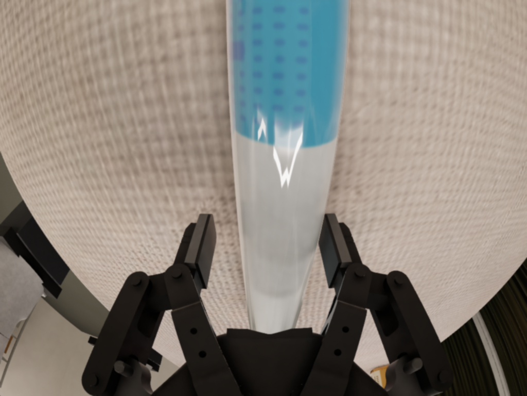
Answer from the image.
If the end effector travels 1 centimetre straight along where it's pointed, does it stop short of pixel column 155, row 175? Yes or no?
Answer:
yes
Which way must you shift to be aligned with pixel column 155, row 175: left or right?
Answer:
left
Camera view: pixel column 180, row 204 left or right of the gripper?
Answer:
left
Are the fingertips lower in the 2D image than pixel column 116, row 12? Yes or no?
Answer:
yes
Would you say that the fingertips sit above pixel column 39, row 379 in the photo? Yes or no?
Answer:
yes
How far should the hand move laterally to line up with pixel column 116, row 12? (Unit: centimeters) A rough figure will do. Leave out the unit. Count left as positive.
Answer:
8
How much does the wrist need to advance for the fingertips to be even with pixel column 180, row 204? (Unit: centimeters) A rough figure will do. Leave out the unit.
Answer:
2
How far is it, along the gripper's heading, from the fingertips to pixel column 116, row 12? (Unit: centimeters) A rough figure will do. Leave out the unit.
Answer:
2
